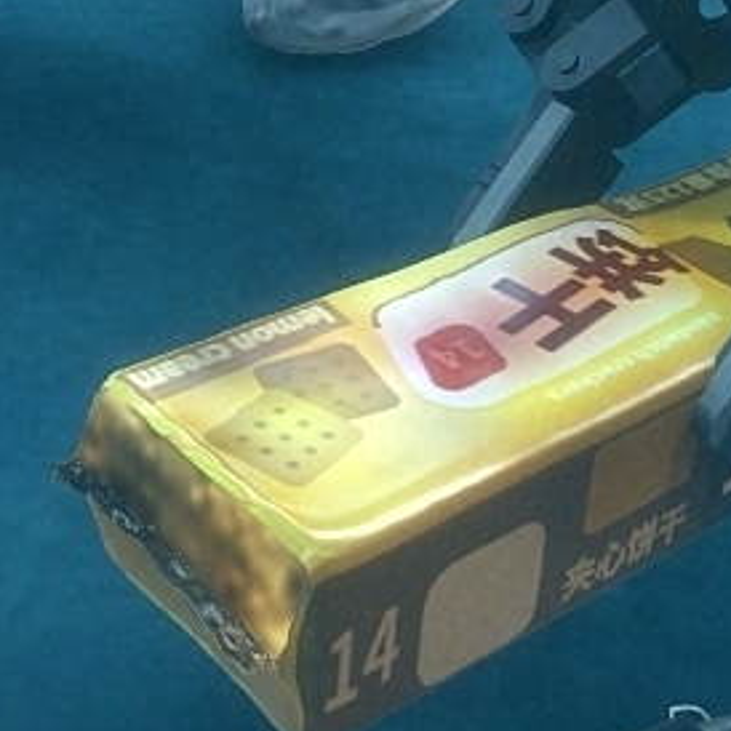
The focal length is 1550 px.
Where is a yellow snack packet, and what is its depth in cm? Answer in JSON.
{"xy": [340, 521], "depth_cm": 21.1}
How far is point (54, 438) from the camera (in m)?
0.355
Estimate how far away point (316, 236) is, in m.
0.447
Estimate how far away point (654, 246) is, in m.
0.286
